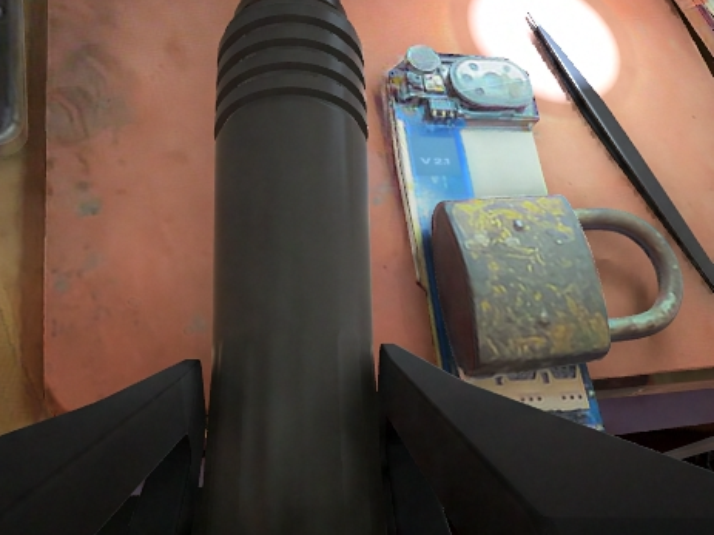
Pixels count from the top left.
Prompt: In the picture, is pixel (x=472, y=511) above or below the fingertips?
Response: Below.

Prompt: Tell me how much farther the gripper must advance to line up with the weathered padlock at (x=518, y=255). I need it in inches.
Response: 2.5 in.

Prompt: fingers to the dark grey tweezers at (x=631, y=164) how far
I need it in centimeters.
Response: 16.5 cm.

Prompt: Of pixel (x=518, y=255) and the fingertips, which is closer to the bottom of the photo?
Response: The fingertips.

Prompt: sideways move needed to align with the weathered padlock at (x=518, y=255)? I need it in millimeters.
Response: Right 59 mm.

